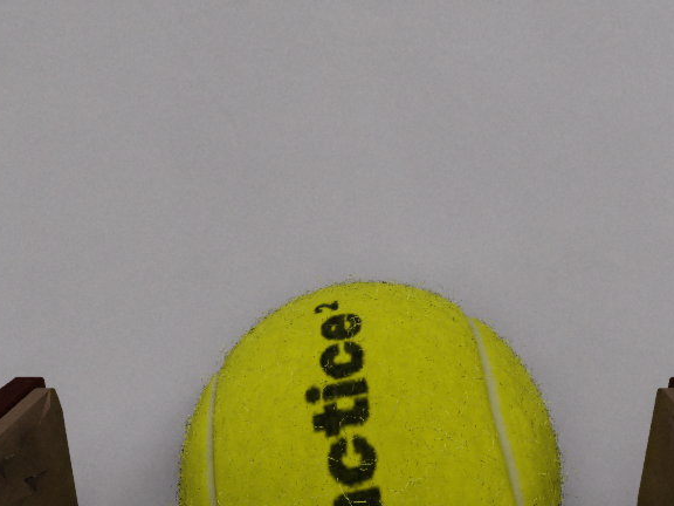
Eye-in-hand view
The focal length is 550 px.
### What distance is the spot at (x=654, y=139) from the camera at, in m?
0.185 m

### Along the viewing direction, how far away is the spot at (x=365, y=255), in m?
0.167 m

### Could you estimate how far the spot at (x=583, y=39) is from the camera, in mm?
217 mm

